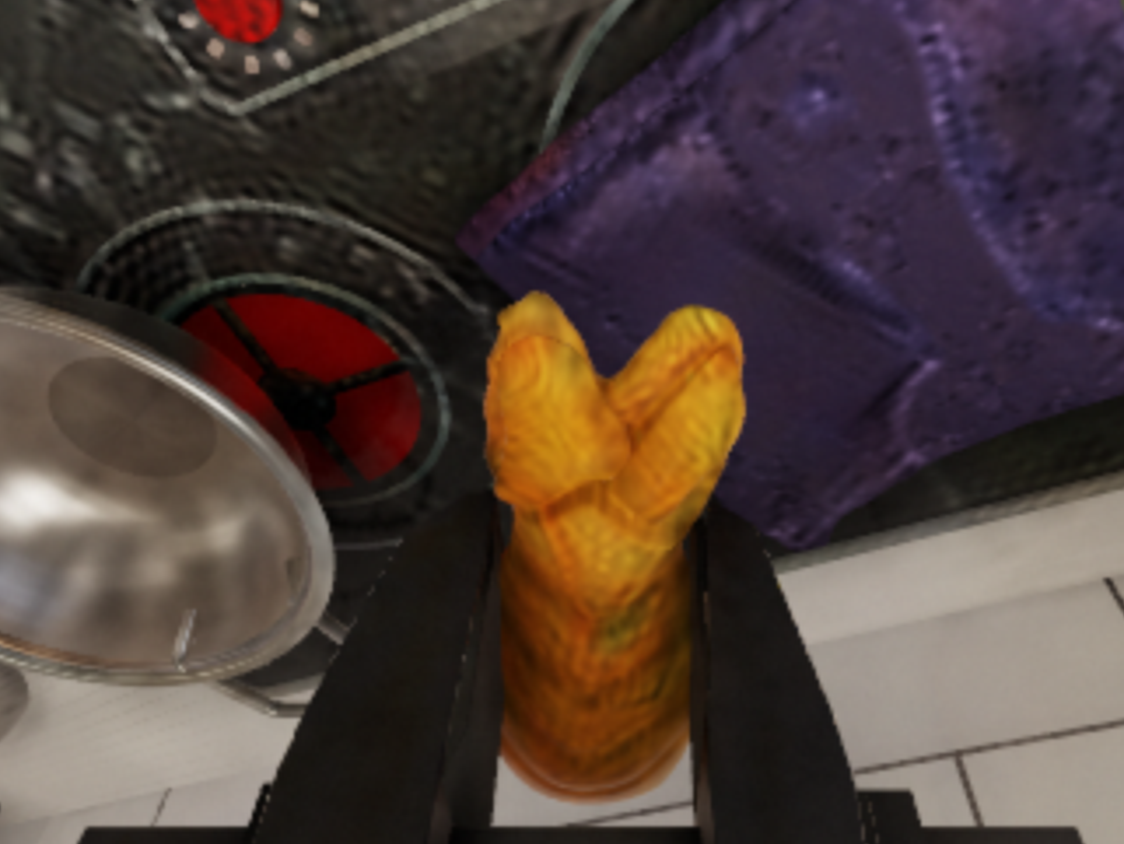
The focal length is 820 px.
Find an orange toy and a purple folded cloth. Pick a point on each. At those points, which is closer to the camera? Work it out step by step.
Orange toy: pixel (572, 558), depth ≈ 9.5 cm
Purple folded cloth: pixel (880, 141), depth ≈ 12.7 cm
Comparison: 9.5 < 12.7
Closer to the camera: orange toy
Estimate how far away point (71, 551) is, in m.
0.180
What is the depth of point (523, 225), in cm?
13.5
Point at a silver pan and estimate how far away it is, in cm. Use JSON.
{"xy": [159, 509], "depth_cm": 18.3}
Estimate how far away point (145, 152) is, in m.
0.137
